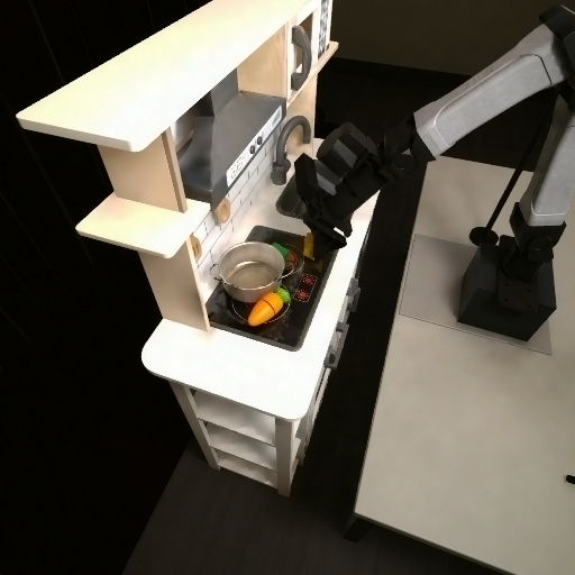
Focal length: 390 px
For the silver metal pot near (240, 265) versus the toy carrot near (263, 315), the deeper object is the silver metal pot.
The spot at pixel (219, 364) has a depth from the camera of 63.3 centimetres.
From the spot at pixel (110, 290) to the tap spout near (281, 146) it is 92.0 centimetres.
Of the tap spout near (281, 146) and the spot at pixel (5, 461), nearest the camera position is the tap spout near (281, 146).
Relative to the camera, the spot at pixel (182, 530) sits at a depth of 95.6 centimetres.
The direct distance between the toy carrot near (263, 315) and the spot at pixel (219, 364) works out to 10.9 centimetres.
